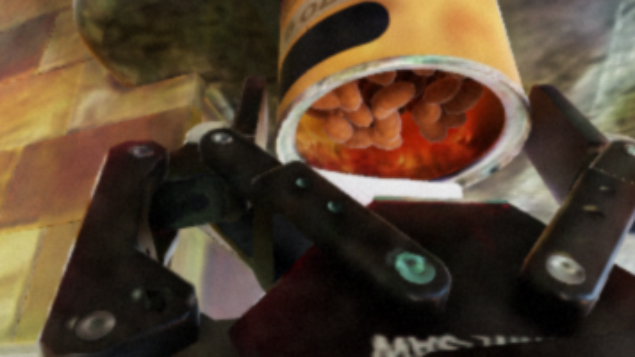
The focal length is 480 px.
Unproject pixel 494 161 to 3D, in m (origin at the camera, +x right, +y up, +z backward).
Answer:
(0.065, 0.006, -0.177)

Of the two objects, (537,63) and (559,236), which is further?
(537,63)

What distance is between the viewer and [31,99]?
0.253 metres

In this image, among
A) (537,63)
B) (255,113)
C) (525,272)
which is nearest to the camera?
(525,272)

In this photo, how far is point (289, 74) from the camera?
15.2 centimetres

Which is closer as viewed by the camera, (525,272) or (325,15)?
(525,272)

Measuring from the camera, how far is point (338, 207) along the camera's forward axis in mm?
90

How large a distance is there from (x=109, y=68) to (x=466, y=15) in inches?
6.32

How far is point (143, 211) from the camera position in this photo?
3.75 inches

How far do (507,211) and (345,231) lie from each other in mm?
40

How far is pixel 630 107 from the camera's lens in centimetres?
24.9

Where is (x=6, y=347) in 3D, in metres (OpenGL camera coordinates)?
(-0.125, -0.067, -0.189)

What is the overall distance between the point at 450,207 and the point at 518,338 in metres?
0.033

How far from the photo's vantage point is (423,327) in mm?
78

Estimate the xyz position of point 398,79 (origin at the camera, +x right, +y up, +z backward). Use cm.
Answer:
(2.9, 3.7, -17.6)

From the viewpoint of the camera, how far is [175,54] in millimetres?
210

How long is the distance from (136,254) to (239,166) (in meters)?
0.031

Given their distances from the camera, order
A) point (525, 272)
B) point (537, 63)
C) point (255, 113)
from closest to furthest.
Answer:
point (525, 272)
point (255, 113)
point (537, 63)

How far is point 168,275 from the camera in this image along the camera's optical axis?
3.18 inches

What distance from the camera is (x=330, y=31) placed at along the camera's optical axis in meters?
0.142

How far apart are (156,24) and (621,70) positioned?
0.209 m

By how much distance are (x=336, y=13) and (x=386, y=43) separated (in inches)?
0.90
